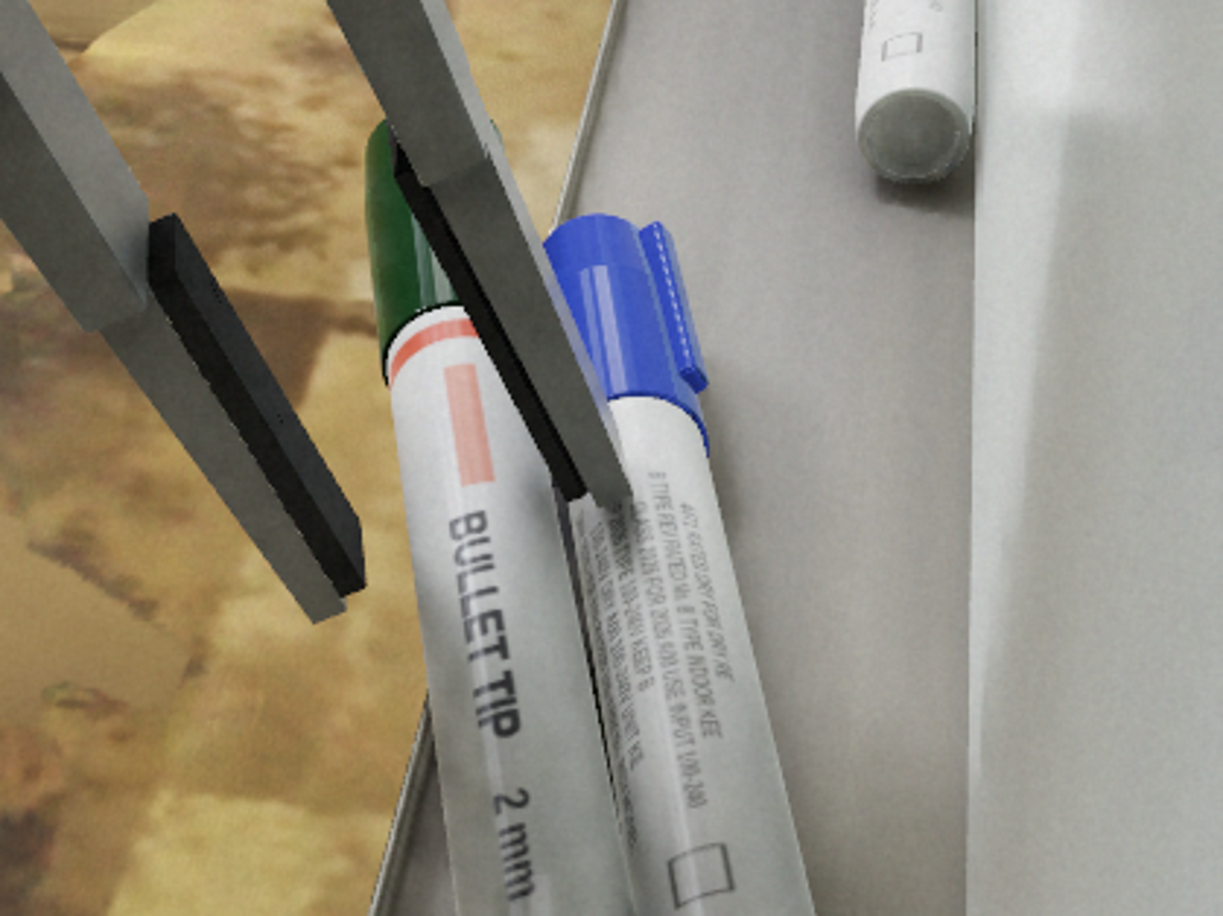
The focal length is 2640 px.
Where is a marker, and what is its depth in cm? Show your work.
Position in the image: (894, 77)
Opposite edges: (858, 83), (974, 83)
Size in pixels = 974 - 858 = 116 px
Real size ~ 1.6 cm
Distance from the camera = focal length * real size / size in pixels = 2640 * 1.6 / 116 = 36.4 cm
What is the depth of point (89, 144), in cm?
25.7
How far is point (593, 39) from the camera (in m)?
2.18
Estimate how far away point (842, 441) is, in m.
0.32
